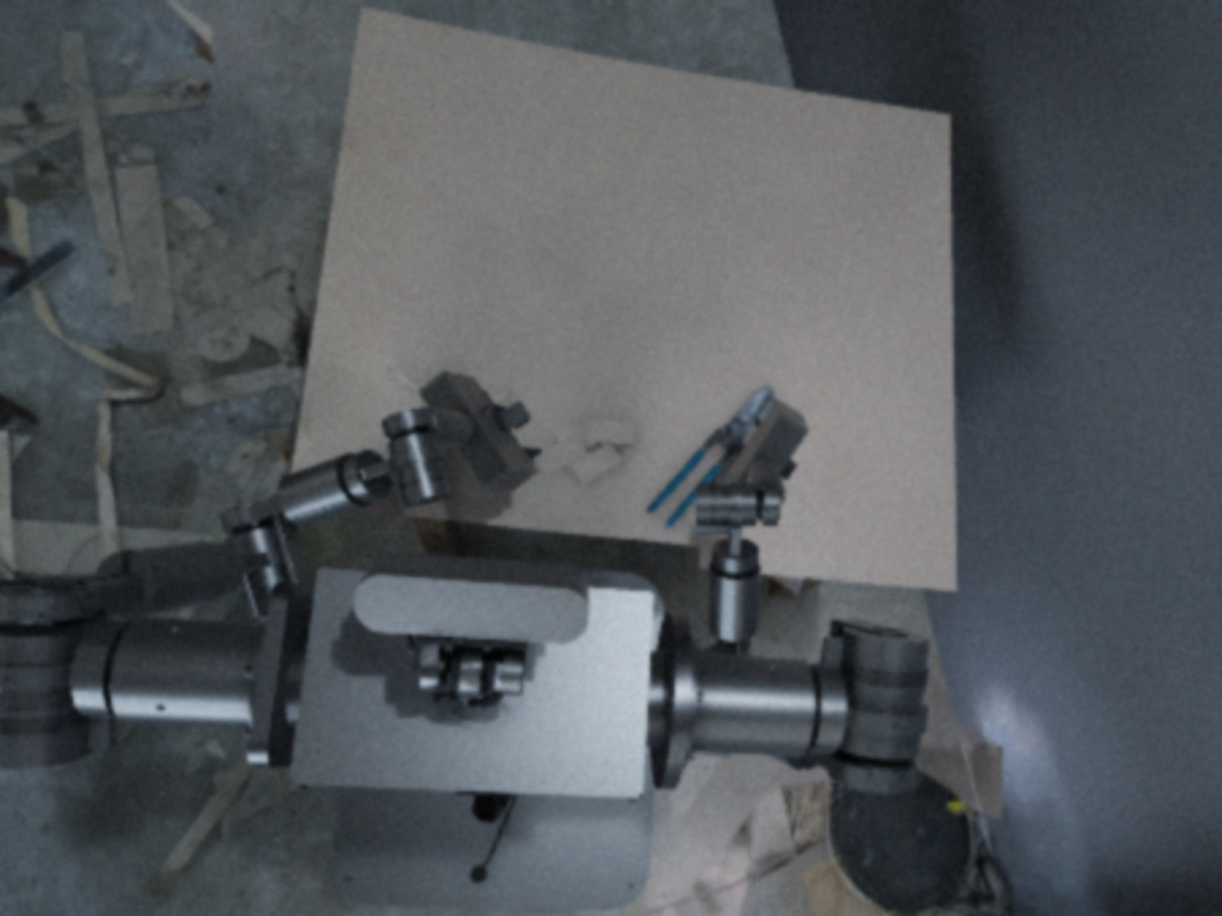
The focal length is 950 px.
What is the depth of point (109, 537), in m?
2.02
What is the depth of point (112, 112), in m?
2.23
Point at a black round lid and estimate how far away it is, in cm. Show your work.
Position in the image: (917, 849)
Edge pixels: (837, 862), (968, 824)
Apparent span = sqrt((968 - 837)^2 + (862 - 824)^2) = 136 px
True span ≈ 32.0 cm
Depth = focal length * true span / apparent span = 950 * 32.0 / 136 = 223.5 cm
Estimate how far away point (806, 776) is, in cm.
213.2
